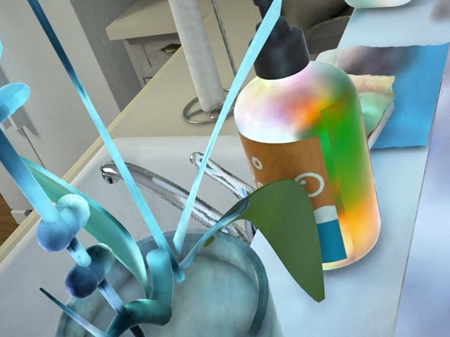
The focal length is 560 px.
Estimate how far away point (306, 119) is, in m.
0.273
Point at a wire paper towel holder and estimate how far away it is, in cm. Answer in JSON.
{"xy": [233, 70], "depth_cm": 109.9}
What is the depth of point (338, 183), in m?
0.293
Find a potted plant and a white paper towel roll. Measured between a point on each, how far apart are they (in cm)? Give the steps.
Potted plant: at (174, 291), depth ≈ 22.5 cm
White paper towel roll: at (208, 85), depth ≈ 106.9 cm
Offset in the image plane ≈ 18.5 cm
Depth offset = 106.9 − 22.5 = 84.4 cm
Total distance = √(offset in the image plane² + depth offset²) = √(18.5² + 84.4²) = 86.4 cm
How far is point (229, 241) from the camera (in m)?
0.221
